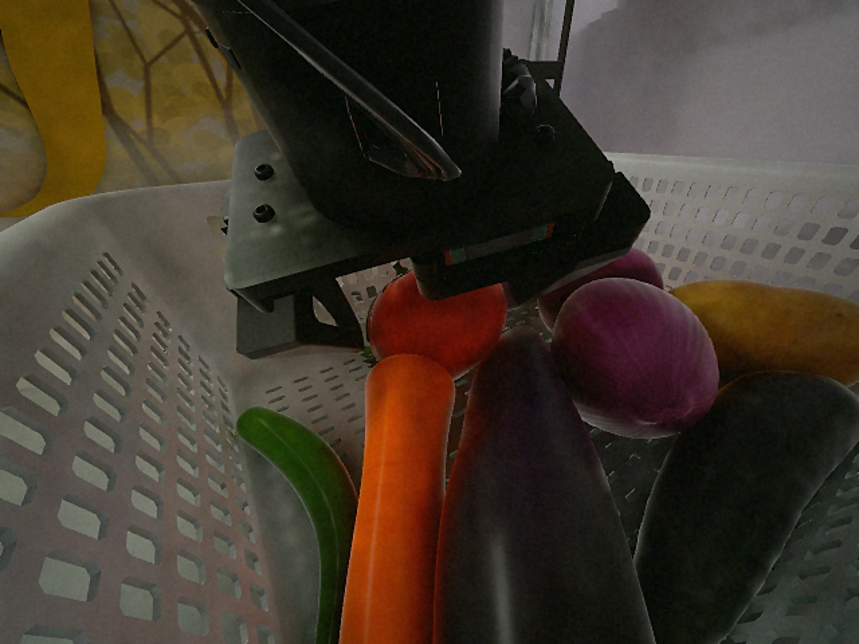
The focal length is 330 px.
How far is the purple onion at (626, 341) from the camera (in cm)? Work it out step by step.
Physical size ≈ 6.9 cm
Edges: (596, 280), (673, 434)
Size in pixels = √((673 - 596)² + (434 - 280)²) = 172 px
Depth = focal length × physical size / size in pixels = 330 × 6.9 / 172 = 13.2 cm
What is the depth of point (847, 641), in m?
0.096
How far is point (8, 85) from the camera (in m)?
0.127
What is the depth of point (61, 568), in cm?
11.6
